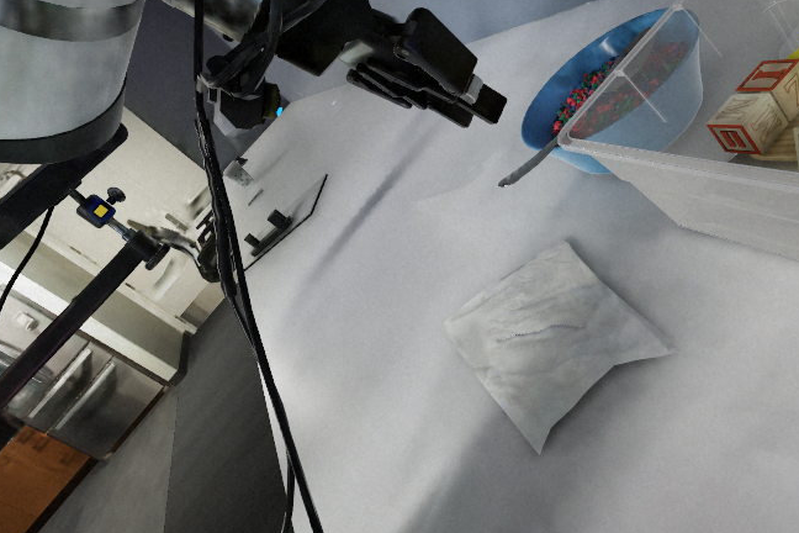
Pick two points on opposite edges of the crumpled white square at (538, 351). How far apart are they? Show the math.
Actual span ≈ 12.3 cm
Edges: (488, 389), (616, 294)
Span in the image = √((616 - 488)² + (389 - 294)²) = 159 px
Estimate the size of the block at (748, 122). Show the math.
Actual span ≈ 4.3 cm
Edges: (726, 100), (770, 144)
Span in the image = √((770 - 726)² + (144 - 100)²) = 62 px
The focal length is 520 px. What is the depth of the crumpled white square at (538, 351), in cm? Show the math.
Depth = focal length · actual span / span in the image = 520 · 12.3 / 159 = 40.2 cm
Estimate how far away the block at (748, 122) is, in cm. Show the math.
Depth = focal length · actual span / span in the image = 520 · 4.3 / 62 = 36.1 cm
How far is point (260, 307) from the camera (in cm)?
102.0
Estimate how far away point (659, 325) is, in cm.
34.6
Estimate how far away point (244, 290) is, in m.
0.340
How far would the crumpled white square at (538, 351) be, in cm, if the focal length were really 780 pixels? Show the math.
Depth = focal length · actual span / span in the image = 780 · 12.3 / 159 = 60.3 cm
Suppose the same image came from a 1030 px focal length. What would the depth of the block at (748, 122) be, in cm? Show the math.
Depth = focal length · actual span / span in the image = 1030 · 4.3 / 62 = 71.4 cm
